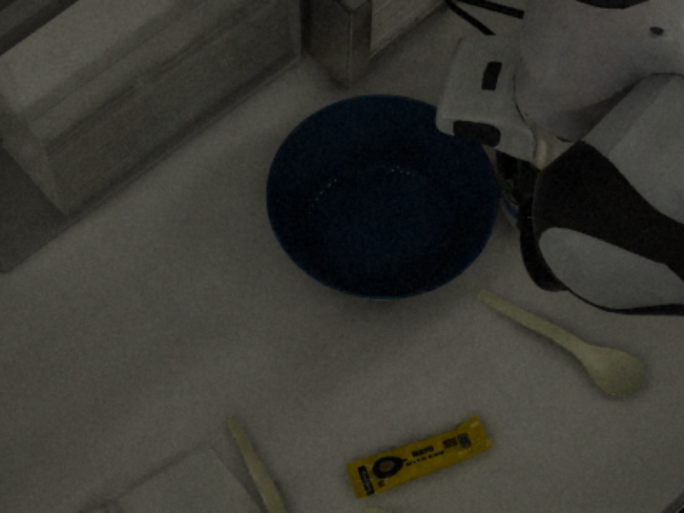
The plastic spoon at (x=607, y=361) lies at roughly 4.7 feet from the camera.
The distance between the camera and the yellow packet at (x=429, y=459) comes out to 4.5 feet.
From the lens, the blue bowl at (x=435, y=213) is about 4.8 feet away.
